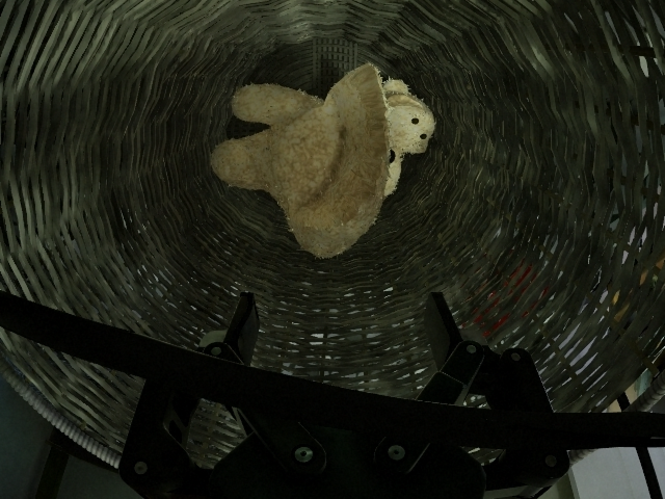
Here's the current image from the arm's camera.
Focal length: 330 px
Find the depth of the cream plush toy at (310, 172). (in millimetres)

approximately 239 millimetres

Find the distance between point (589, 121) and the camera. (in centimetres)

approximately 8.8 centimetres

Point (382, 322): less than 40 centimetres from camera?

yes

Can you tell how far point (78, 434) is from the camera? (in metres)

approximately 0.109 metres

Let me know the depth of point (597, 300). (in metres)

approximately 0.109 metres

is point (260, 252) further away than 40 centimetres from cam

no

